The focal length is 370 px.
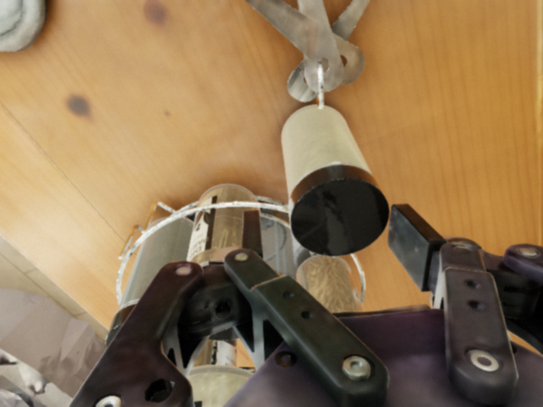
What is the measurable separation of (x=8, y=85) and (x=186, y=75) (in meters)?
0.11

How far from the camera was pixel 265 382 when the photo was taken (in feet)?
0.25

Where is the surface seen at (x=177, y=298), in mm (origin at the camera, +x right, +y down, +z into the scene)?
(-26, 27, 102)

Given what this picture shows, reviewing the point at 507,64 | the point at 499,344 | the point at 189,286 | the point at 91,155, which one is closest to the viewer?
the point at 499,344

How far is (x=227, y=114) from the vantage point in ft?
0.76

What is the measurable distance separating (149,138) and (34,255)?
152 millimetres

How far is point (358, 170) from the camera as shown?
6.43 inches

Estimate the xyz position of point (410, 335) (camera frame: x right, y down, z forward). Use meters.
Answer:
(0.034, 0.032, 0.090)

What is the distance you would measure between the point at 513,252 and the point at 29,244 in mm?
319

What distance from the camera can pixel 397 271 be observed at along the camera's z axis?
1.050 ft

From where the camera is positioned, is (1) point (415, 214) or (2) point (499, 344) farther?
(1) point (415, 214)

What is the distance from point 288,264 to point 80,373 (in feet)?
5.88

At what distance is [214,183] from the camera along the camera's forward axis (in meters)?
0.26

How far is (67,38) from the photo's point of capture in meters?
0.20

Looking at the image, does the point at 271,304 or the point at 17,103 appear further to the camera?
the point at 17,103

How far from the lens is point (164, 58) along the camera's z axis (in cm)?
21.1

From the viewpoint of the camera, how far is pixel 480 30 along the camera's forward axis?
209 mm
